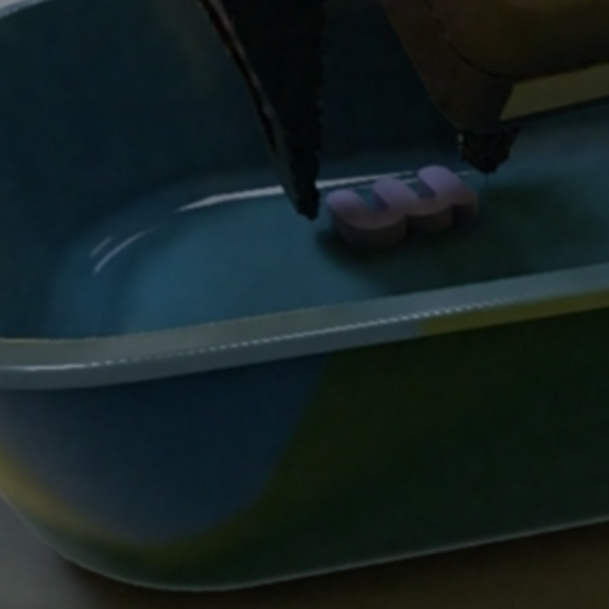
What depth does the camera see point [9, 101] at?
206 millimeters
In this picture, how far from the camera is point [516, 116]?
110 millimeters
Find the real distance, not the image one, between point [422, 381] and point [290, 342].
21 millimeters
Find the depth of point [406, 226].
219 millimeters
Which one is more distant from the lens: point [594, 215] or point [422, 381]?
Point [594, 215]
